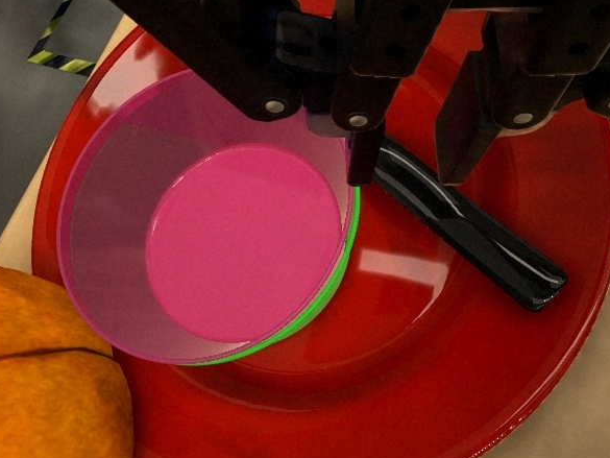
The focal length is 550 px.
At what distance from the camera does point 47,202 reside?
27.0cm

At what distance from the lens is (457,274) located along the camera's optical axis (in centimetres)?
22.9

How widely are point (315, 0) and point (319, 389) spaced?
186mm

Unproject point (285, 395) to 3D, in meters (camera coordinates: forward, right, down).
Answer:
(0.223, -0.008, 0.067)

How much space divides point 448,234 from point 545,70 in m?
0.121

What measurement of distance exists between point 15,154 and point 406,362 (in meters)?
1.724

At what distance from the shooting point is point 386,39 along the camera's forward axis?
9.0 cm

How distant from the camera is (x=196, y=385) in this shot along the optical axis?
0.757 ft

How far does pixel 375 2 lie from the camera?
8.3 cm

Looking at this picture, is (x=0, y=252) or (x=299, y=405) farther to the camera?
(x=0, y=252)

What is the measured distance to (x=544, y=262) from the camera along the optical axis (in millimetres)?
199

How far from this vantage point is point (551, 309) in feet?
0.650

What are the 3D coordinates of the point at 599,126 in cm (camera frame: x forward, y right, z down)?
(21.1, 11.2, -3.9)

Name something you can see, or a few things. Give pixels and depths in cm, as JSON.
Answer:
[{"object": "black serving spoon", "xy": [530, 265], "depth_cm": 20.0}]

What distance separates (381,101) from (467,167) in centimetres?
4.7

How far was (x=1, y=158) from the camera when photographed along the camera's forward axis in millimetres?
1668

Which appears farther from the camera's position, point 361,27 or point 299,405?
point 299,405
